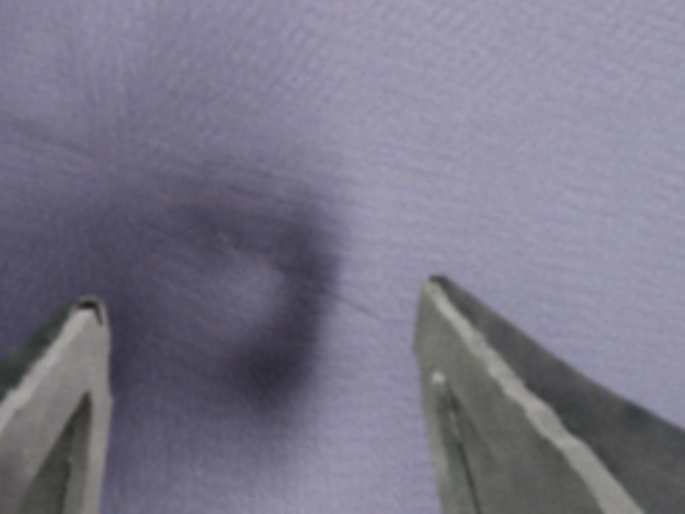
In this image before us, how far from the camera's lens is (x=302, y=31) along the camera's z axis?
115 millimetres

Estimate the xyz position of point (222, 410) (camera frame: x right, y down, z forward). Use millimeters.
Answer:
(-25, 30, 124)

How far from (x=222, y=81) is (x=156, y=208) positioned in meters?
0.03

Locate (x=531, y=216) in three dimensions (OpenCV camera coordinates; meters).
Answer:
(0.039, -0.009, 0.133)

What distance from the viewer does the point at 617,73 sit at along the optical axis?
0.12 m

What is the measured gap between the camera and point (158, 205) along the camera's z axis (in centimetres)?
11.7

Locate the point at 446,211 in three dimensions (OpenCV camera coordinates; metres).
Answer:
(0.021, -0.010, 0.129)

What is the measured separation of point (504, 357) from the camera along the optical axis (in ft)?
0.24

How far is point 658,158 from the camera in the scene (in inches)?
5.27

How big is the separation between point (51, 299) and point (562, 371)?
0.10 m

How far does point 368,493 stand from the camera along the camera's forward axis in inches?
5.43

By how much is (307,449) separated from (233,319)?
1.26 inches

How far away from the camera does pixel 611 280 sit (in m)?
0.14

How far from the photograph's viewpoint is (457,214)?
0.13 meters

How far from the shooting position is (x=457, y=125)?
124mm
